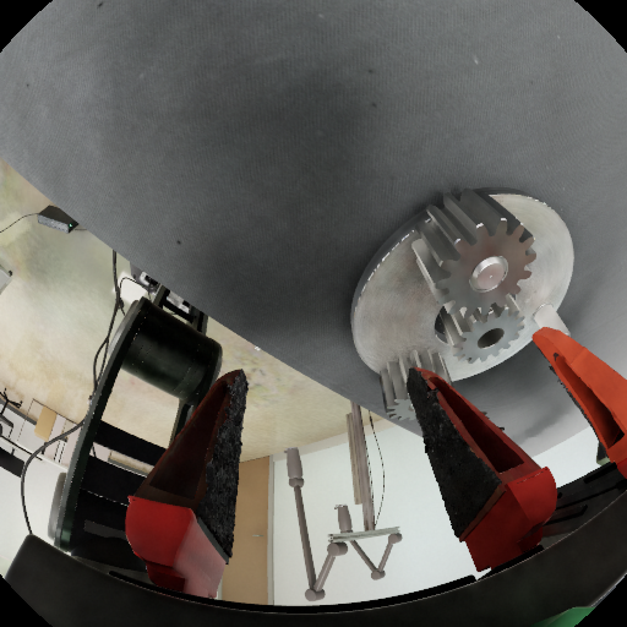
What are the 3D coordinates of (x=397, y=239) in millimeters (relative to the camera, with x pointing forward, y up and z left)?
(104, 29, -33)

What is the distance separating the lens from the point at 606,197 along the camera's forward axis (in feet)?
0.27

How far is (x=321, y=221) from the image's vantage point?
10.4 centimetres

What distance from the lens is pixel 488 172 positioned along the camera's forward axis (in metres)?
0.09

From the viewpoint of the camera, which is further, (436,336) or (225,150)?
(436,336)

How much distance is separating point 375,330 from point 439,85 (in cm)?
11.1

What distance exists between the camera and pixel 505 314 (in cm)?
10.7

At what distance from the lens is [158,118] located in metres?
0.07

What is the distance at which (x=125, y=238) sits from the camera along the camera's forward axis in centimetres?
10.2

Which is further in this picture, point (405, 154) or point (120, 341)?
point (120, 341)

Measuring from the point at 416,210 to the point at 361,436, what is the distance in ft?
3.84

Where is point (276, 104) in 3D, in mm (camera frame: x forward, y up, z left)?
(72, 67, 12)

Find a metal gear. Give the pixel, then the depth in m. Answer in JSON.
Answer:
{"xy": [479, 224], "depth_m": 0.069}

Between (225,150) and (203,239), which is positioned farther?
(203,239)

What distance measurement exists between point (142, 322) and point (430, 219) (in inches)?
15.87

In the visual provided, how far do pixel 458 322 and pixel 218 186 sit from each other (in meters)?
0.12

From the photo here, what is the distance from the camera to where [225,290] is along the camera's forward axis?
127 mm

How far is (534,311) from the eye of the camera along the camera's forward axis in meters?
0.13
